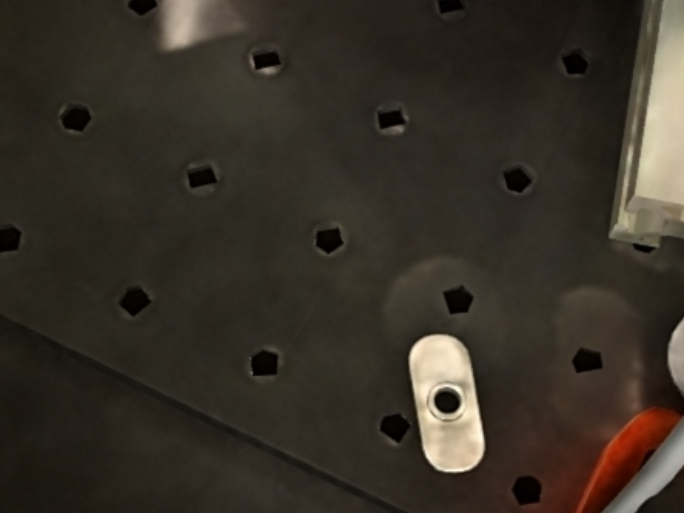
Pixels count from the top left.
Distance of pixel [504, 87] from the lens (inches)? I'd say 11.3 inches.
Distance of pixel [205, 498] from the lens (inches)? I'd say 11.0 inches.
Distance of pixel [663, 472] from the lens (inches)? I'd say 9.8 inches.
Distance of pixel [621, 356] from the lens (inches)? I'd say 10.8 inches.
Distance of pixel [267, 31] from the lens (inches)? I'd say 11.4 inches.
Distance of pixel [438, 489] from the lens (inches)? I'd say 10.5 inches.
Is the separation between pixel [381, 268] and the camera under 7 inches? No.
